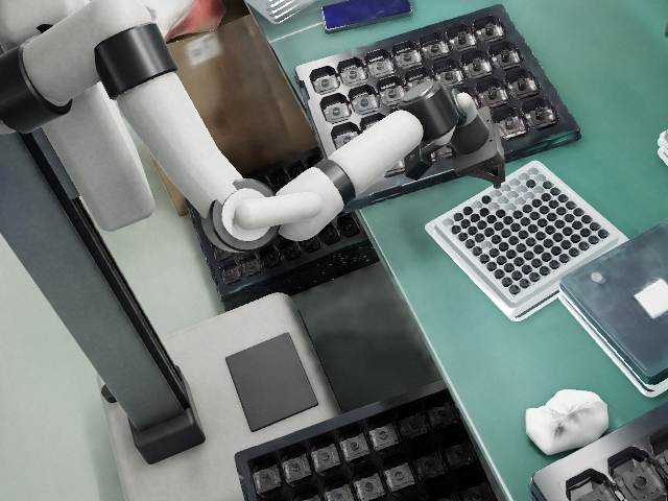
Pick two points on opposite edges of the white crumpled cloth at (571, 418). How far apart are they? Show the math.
Real size: about 10.9 cm
Opposite edges: (526, 430), (607, 409)
Apparent size = sqrt((607 - 526)^2 + (430 - 409)^2) = 84 px
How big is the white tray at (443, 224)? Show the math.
Real size: about 21.3 cm
Opposite edges: (470, 278), (575, 193)
Apparent size = sqrt((575 - 470)^2 + (278 - 193)^2) = 135 px
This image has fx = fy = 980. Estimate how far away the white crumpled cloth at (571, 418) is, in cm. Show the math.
Distance from the camera = focal length * real size / apparent size = 980 * 10.9 / 84 = 127.2 cm
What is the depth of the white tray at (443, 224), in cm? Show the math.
Distance from the camera = focal length * real size / apparent size = 980 * 21.3 / 135 = 154.6 cm
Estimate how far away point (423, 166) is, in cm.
142.4
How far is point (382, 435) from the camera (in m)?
1.659
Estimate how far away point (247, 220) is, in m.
1.137
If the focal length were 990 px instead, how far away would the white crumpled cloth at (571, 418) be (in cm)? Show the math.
Distance from the camera = focal length * real size / apparent size = 990 * 10.9 / 84 = 128.5 cm
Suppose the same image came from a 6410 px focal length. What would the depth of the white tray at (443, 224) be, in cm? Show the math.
Distance from the camera = focal length * real size / apparent size = 6410 * 21.3 / 135 = 1011.4 cm
